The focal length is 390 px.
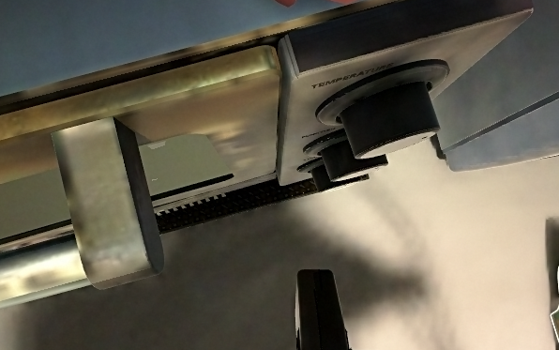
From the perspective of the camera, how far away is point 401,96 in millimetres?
118

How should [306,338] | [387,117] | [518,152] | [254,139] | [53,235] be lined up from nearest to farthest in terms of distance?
[306,338]
[387,117]
[254,139]
[518,152]
[53,235]

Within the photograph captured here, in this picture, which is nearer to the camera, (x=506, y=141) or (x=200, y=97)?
(x=200, y=97)

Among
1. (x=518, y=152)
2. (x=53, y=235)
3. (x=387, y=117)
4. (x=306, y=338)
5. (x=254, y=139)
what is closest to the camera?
(x=306, y=338)

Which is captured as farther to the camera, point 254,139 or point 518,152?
point 518,152

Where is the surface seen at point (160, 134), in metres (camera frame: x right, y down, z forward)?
(-0.038, -0.013, 0.125)

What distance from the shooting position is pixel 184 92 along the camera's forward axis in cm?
9.9

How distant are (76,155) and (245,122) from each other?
57 millimetres

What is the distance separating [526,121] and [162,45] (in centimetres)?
20.7

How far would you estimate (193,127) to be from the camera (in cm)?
12.7

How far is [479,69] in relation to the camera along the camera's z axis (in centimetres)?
24.9

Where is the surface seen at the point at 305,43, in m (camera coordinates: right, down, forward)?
(0.006, -0.032, 0.097)

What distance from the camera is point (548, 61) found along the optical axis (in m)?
0.193

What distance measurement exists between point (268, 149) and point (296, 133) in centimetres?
4.2

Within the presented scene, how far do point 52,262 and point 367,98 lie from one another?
9.7cm

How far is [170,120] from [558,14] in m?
0.182

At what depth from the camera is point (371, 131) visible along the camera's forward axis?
0.120m

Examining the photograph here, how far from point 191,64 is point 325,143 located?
8.9 centimetres

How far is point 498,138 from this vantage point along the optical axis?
24.7 cm

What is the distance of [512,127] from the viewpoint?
0.232m

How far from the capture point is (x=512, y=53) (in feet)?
0.710

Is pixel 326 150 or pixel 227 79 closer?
pixel 227 79

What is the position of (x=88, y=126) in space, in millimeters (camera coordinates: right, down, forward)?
(-48, -12, 99)
